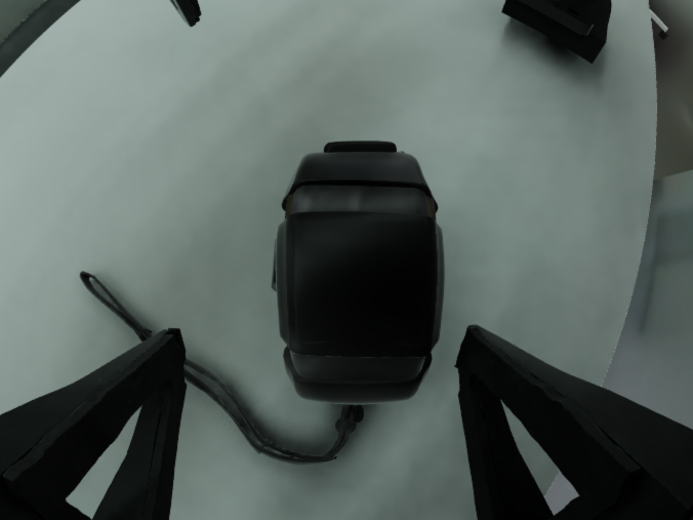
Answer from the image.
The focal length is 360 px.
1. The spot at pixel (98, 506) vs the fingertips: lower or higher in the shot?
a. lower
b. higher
a. lower
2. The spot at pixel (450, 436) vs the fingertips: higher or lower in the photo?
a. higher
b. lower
b. lower
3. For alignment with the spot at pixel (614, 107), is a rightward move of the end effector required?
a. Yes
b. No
a. Yes
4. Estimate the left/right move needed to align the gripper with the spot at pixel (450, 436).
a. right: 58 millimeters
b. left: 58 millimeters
a. right: 58 millimeters
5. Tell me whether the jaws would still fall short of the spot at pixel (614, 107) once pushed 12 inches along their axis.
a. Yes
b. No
b. No
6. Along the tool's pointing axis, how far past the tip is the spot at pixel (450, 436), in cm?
1.2 centimeters
